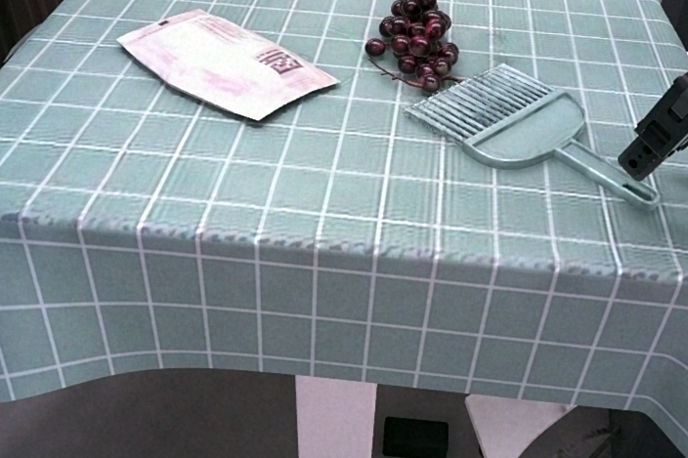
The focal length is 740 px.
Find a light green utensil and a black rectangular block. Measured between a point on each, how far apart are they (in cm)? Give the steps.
Light green utensil: at (517, 149), depth ~ 54.9 cm
Black rectangular block: at (420, 439), depth ~ 111.9 cm
Difference across the image ~ 41.6 cm
Depth difference = 111.9 - 54.9 = 57.0 cm
Distance = sqrt(difference across the image**2 + depth difference**2) = sqrt(41.6**2 + 57.0**2) = 70.6 cm
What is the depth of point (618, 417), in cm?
115.1
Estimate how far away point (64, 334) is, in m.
0.515
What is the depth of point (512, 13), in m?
0.731
